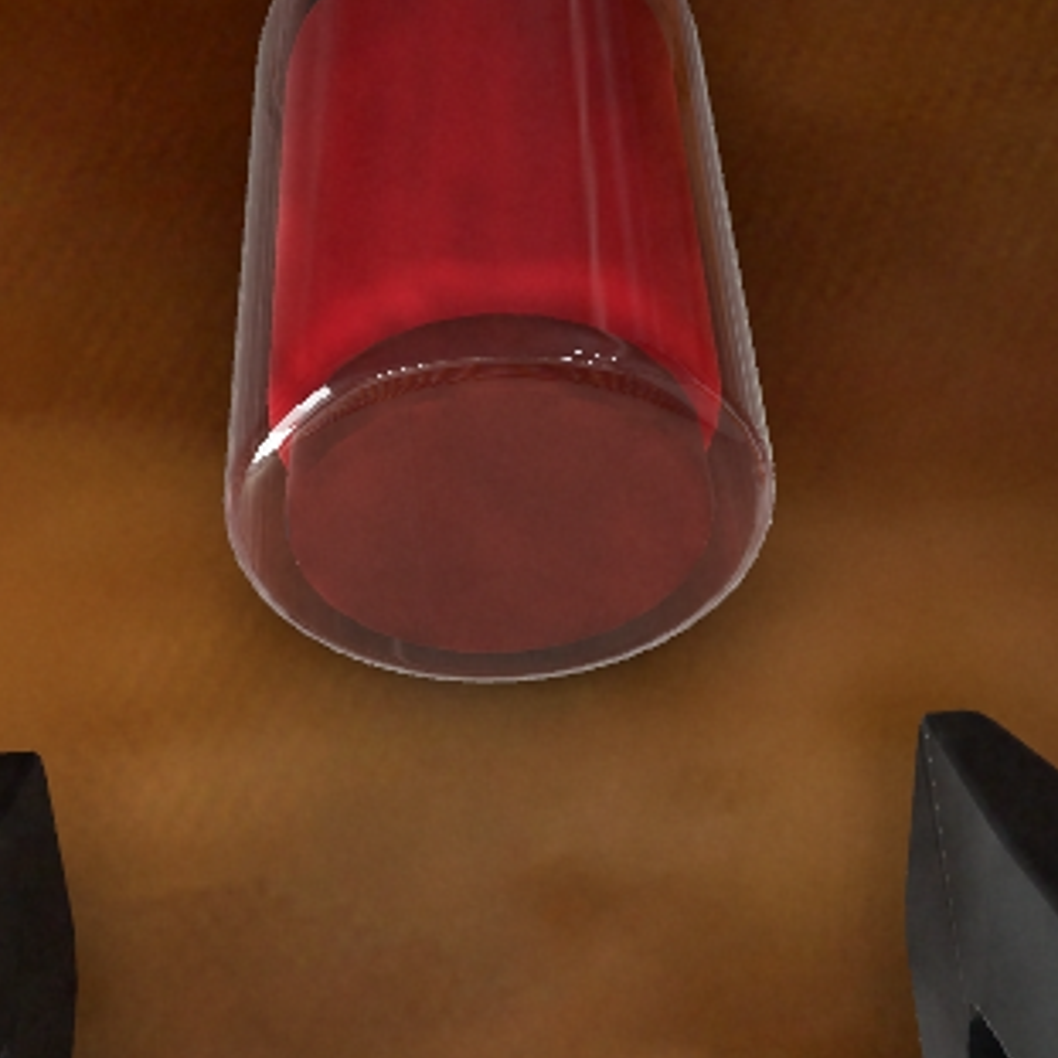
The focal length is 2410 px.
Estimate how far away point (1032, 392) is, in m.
0.153
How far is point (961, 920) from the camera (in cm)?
10.6
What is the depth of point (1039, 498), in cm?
14.8
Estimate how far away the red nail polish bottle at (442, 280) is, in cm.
13.0
